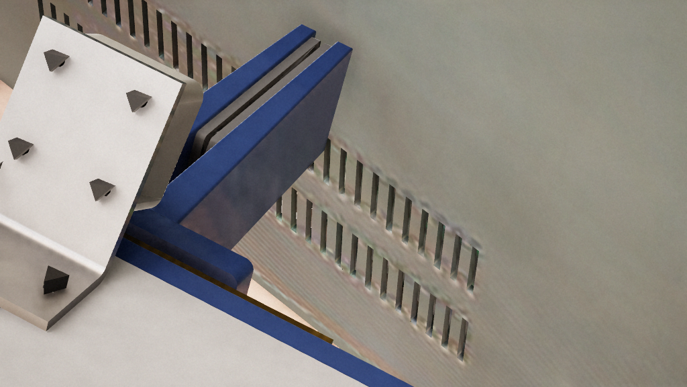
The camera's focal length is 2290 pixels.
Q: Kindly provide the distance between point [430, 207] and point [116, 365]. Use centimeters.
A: About 15.9 cm.
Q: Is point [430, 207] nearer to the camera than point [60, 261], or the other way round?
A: Point [60, 261].
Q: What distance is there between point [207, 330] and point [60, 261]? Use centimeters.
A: About 2.7 cm.
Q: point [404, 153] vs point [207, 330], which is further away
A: Point [404, 153].
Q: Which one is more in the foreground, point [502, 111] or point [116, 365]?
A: Point [116, 365].
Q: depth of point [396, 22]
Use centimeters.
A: About 46.9 cm.
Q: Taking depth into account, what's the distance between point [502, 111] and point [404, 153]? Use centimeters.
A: About 4.4 cm.
